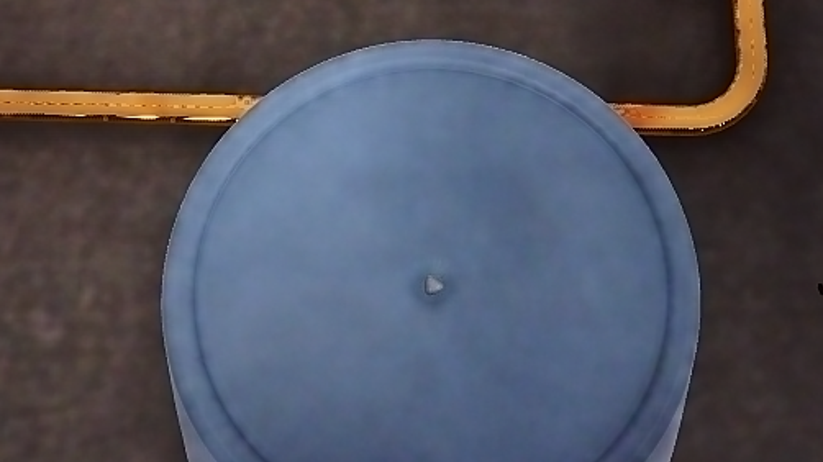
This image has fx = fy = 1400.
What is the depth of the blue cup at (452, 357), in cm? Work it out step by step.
True size ≈ 5.4 cm
Endpoints: (167, 357), (695, 357)
Apparent size = 695 - 167 = 528 px
Distance = focal length * true size / apparent size = 1400 * 5.4 / 528 = 14.3 cm
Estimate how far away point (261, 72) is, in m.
0.27
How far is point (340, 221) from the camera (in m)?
0.15
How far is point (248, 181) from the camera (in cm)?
14.9
